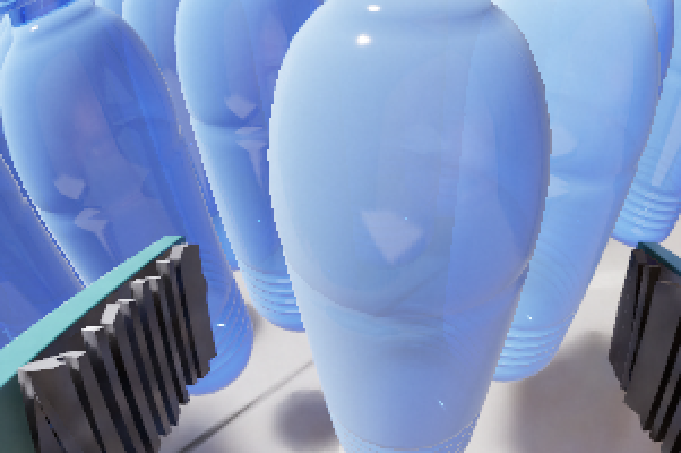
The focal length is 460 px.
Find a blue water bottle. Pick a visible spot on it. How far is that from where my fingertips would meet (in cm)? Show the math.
Where the fingertips would meet: at (412, 304), depth ≈ 8.0 cm
Blue water bottle: at (376, 216), depth ≈ 6.9 cm
Ahead = object depth − fingertip depth = 6.9 − 8.0 = -1.1 cm
Right of the fingertips ≈ -0.6 cm
Down from the fingertips ≈ -1.4 cm
Total distance = √(ahead² + right² + down²) = √((-1.1)² + (-0.6)² + (-1.4)²) = 1.9 cm
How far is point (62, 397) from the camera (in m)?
0.04
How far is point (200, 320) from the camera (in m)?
0.08
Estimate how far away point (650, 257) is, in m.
0.07
